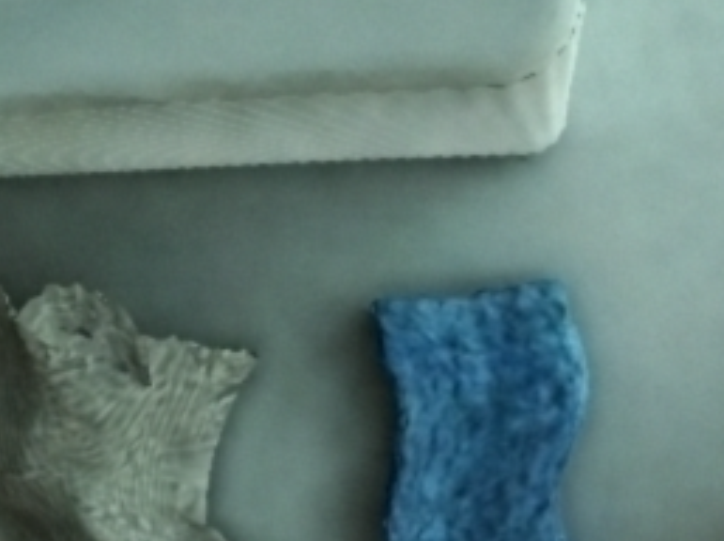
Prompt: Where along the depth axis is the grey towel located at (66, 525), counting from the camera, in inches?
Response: roughly 11.2 in

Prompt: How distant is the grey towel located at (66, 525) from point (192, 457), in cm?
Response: roughly 5.4 cm

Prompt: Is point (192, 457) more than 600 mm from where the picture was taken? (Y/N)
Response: N

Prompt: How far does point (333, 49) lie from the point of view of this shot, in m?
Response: roughly 0.114 m

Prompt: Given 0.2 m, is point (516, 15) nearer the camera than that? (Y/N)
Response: Y

